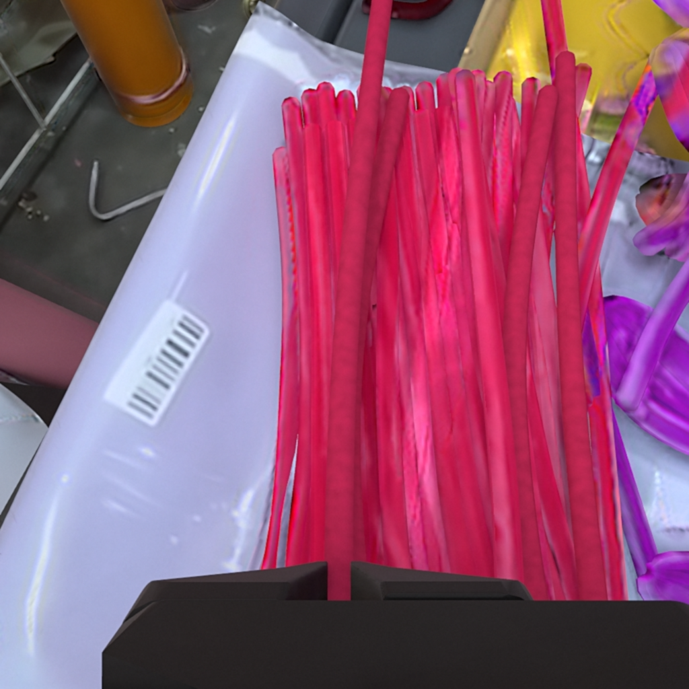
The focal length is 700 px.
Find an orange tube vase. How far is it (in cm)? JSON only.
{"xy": [161, 86], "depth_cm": 85.7}
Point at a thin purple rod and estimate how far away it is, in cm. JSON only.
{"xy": [632, 506], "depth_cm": 21.1}
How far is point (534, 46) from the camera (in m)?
0.30
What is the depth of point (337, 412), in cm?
17.4
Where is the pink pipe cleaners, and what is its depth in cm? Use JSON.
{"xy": [504, 463], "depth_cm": 18.3}
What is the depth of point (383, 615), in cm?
8.2
